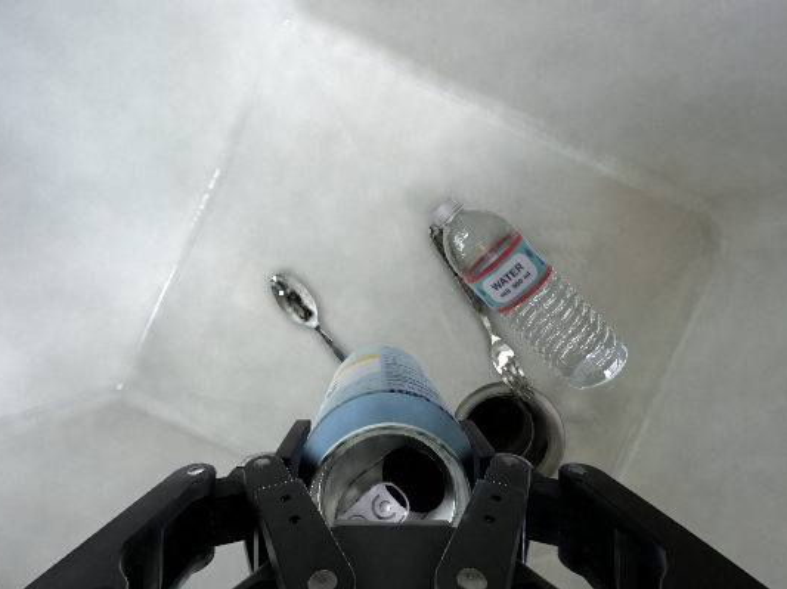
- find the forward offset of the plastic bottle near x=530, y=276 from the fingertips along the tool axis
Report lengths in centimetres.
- 11.1 centimetres.
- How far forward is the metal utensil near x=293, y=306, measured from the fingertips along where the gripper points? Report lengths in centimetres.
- 16.3 centimetres.
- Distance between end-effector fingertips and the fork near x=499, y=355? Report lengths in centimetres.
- 20.5 centimetres.
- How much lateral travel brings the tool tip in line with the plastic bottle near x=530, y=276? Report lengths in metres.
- Right by 0.115 metres.
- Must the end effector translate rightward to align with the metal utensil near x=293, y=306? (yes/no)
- No.
